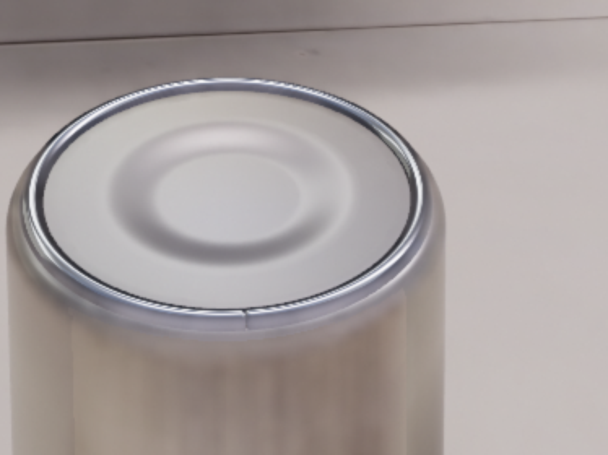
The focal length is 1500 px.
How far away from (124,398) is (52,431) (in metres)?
0.014

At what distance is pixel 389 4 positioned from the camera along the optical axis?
40.2 cm

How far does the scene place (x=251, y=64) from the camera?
0.378 meters

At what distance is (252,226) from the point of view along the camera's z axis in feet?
0.518

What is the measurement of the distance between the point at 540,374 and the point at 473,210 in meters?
0.052

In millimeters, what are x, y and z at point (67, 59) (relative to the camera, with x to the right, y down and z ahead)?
(-59, -42, 377)

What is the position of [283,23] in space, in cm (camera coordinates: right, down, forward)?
(-0.5, -5.3, 39.3)

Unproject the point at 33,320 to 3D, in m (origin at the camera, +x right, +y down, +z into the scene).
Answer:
(-0.027, 0.009, 0.154)

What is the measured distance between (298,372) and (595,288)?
0.585 feet

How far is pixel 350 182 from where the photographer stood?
16.3 centimetres

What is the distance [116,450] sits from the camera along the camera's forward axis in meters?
0.154

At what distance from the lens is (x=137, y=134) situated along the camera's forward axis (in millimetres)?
169

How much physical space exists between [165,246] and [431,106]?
21.8cm

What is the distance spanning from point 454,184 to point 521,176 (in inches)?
0.63

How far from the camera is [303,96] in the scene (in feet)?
0.575

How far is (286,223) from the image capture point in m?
0.158

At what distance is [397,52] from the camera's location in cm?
38.3
